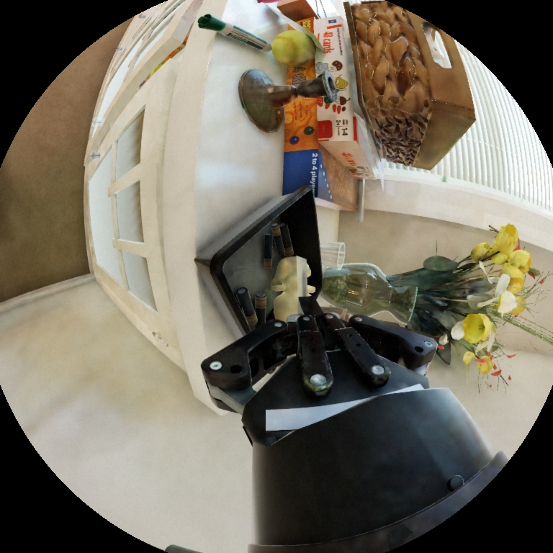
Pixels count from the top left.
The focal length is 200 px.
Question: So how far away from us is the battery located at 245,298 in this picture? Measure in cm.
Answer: Somewhere near 21.6cm.

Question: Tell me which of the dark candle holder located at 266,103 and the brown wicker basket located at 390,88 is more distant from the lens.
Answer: The farther one is the dark candle holder.

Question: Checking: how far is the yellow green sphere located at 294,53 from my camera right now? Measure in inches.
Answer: The camera is 6.0in from the yellow green sphere located at 294,53.

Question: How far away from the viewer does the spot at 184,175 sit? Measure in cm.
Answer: Roughly 15.7cm from the viewpoint.

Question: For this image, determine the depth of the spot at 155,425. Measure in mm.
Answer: Roughly 201mm.

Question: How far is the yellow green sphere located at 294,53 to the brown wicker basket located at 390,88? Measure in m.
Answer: Roughly 0.147m.

